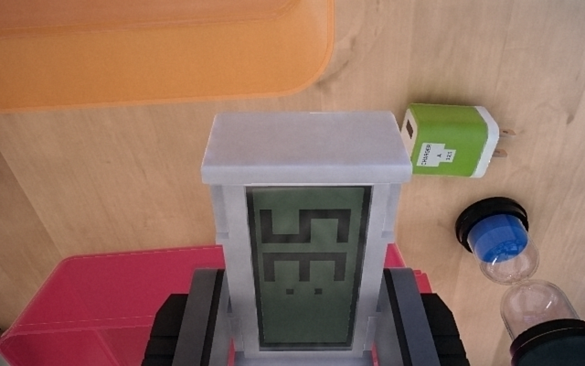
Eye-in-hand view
Which is the closer of the two, the hourglass @ (536, 303) or the white digital timer @ (302, 293)?
=> the white digital timer
Which is the closer of the two, the point at (195, 156) or the point at (320, 173)?
=> the point at (320, 173)
Which is the closer of the two, the point at (263, 120) or the point at (584, 188)?
=> the point at (263, 120)
Which is the closer of the two, the point at (423, 88) or the point at (363, 170)?
=> the point at (363, 170)
Please determine how far apart the hourglass @ (536, 303) and the white digital timer @ (302, 293) are. In centimeters, please. A rough figure will do.
=> ~19 cm
What's the camera's distance to the point at (389, 285), in centimeters? A rough figure will do.
=> ~9 cm
